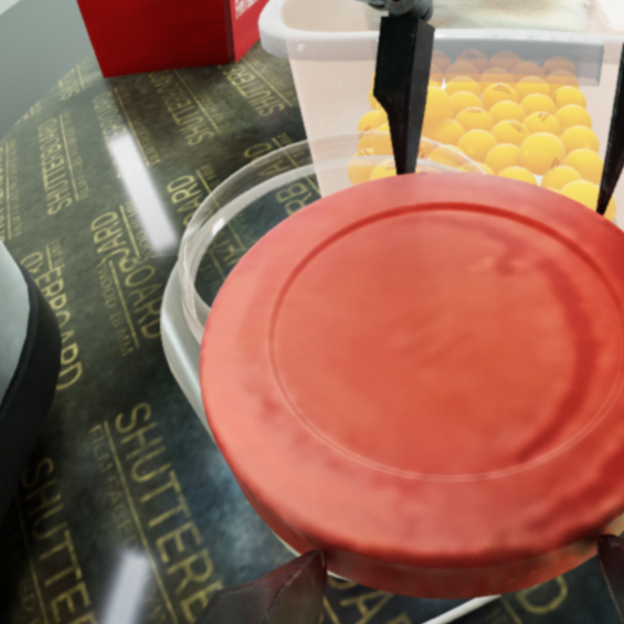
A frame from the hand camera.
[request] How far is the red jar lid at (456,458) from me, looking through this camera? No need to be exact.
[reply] 13 cm
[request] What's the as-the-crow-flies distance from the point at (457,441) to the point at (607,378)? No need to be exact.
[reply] 4 cm
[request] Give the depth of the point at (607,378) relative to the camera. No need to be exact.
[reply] 14 cm
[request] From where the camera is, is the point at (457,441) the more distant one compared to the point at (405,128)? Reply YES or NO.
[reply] NO
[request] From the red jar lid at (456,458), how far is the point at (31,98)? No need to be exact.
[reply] 112 cm
